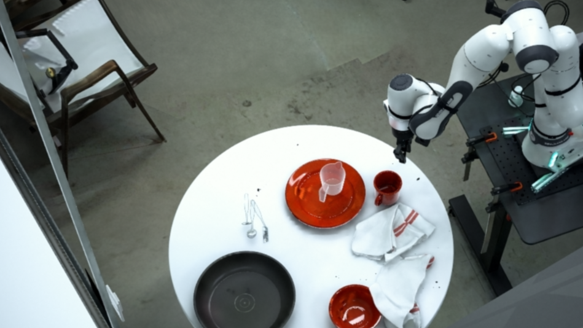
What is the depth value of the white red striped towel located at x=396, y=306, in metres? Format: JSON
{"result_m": 3.87}
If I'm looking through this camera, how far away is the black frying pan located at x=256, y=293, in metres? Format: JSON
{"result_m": 3.94}
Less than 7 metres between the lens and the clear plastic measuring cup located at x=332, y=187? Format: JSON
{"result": true}
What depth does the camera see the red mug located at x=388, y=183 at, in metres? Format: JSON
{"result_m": 4.12}
